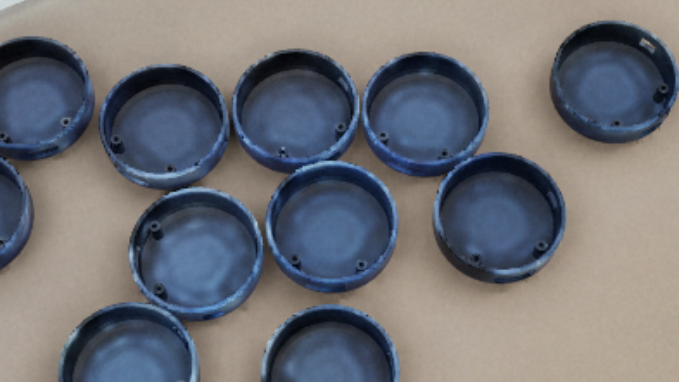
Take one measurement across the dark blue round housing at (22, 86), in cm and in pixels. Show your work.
Physical size ≈ 3.0 cm
Opposite edges: (1, 43), (56, 153)
Size in the image = √((56 − 1)² + (153 − 43)²) = 123 px
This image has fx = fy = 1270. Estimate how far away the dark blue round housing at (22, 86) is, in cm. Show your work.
Distance from the camera = focal length × physical size ÷ size in the image = 1270 × 3.0 ÷ 123 = 31.0 cm
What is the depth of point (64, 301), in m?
0.288
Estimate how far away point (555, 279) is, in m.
0.290
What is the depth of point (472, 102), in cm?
30.5
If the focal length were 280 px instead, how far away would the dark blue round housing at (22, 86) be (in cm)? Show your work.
Distance from the camera = focal length × physical size ÷ size in the image = 280 × 3.0 ÷ 123 = 6.8 cm
